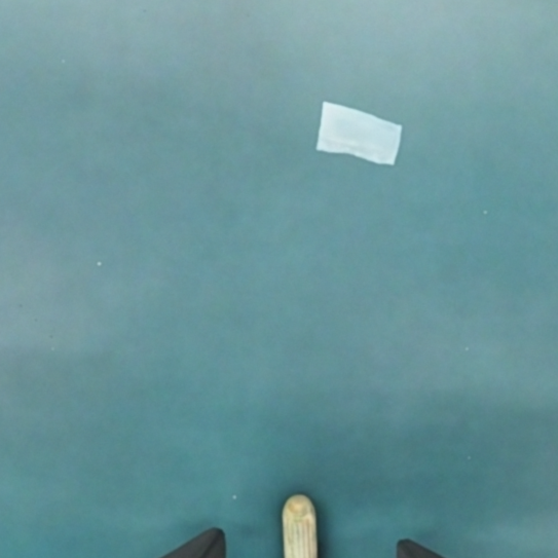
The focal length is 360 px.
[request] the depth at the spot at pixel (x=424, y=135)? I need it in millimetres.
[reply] 77
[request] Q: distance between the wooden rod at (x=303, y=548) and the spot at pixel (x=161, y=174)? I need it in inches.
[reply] 3.7
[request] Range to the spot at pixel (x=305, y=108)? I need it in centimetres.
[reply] 7.6
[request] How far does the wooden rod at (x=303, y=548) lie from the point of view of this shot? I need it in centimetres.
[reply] 9.0
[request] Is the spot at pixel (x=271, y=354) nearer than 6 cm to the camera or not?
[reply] No.
